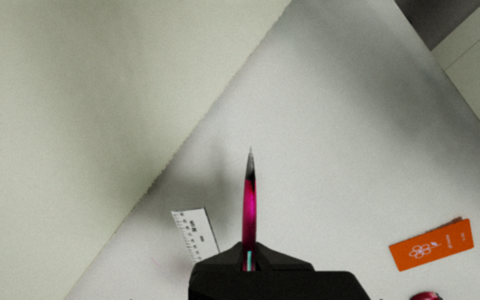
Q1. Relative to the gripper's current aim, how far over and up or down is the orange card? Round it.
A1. Approximately 0.21 m to the right and 0.06 m down.

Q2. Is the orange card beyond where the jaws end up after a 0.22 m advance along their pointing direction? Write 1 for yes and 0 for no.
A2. 0

